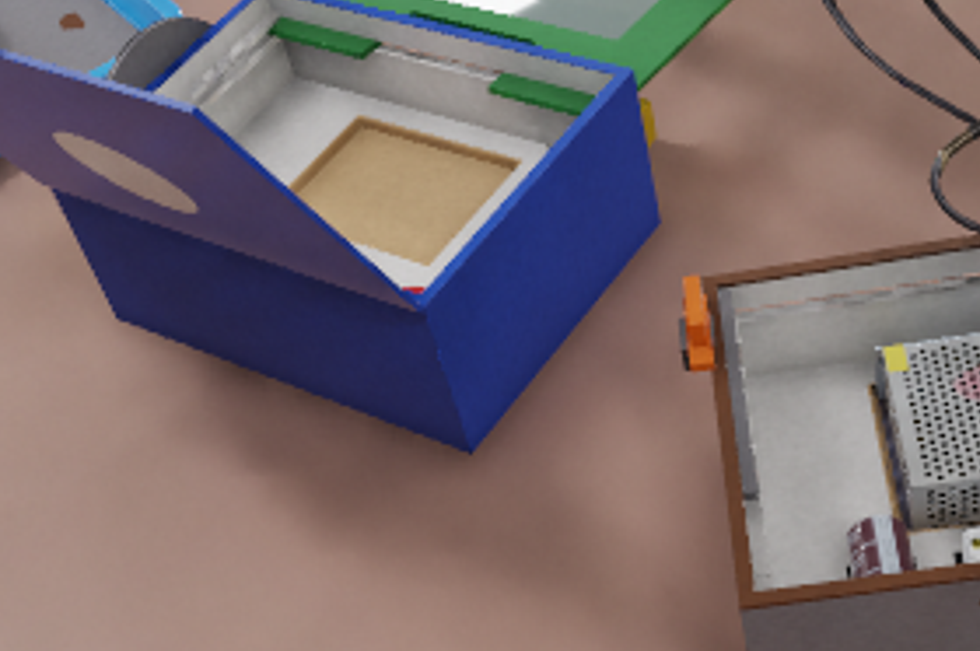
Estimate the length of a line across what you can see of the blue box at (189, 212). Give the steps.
Real size ≈ 23.3 cm
Opposite edges: (160, 335), (240, 0)
Size in pixels = sqrt((240 - 160)^2 + (335 - 0)^2) = 344 px
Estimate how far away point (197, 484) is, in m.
1.077
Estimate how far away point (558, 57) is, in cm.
107.5
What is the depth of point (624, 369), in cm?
107.0
